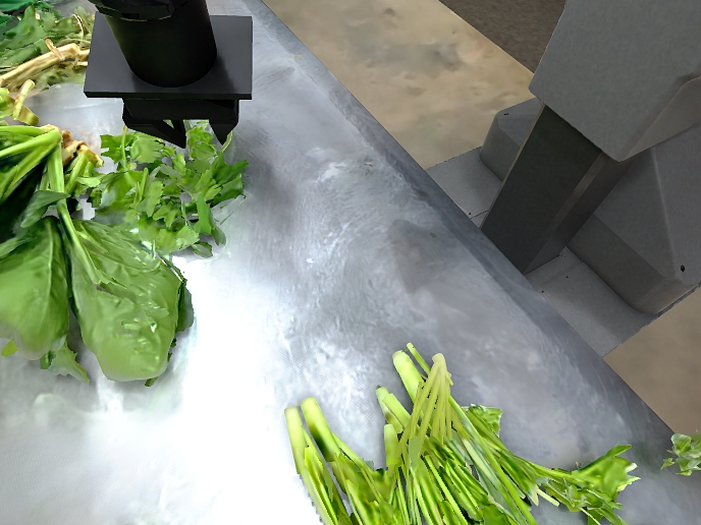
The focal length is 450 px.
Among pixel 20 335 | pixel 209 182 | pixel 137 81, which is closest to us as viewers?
pixel 20 335

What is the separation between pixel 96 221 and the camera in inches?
13.43

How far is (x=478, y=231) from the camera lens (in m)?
0.370

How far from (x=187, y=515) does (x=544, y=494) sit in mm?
200

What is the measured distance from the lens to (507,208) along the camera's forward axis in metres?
0.780

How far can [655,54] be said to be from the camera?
1.545 ft

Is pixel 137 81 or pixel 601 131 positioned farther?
pixel 601 131

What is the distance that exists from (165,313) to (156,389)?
2.05 inches

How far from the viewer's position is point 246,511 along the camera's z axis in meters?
0.250

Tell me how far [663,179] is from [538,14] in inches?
58.98

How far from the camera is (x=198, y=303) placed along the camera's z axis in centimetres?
31.6

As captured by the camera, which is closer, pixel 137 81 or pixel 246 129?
pixel 137 81

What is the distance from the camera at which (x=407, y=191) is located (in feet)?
1.278

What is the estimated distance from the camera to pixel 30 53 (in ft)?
1.408

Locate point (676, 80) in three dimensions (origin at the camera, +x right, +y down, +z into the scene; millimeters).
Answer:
(335, -187, 465)

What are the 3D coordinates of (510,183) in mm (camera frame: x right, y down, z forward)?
(265, -131, 750)

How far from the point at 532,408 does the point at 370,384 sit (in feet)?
0.347
